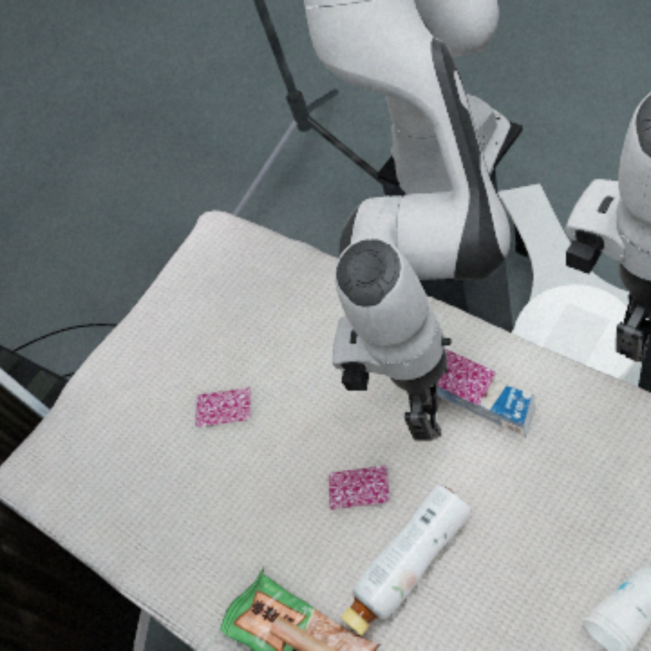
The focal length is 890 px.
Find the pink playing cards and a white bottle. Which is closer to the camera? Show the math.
Pink playing cards: pixel (360, 487), depth ≈ 126.6 cm
White bottle: pixel (377, 594), depth ≈ 113.6 cm
Depths: 113.6 < 126.6
Answer: white bottle
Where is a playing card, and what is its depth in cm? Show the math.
Location: (221, 407)
Edges: (195, 411), (250, 403)
Size in pixels = √((250 - 195)² + (411 - 403)²) = 56 px
Actual size ≈ 8.8 cm
Depth = focal length × actual size / size in pixels = 890 × 8.8 / 56 = 139.9 cm
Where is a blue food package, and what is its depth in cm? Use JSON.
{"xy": [503, 398], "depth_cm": 125.3}
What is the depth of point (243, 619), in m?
1.182
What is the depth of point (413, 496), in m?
1.253
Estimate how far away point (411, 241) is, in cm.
95.9
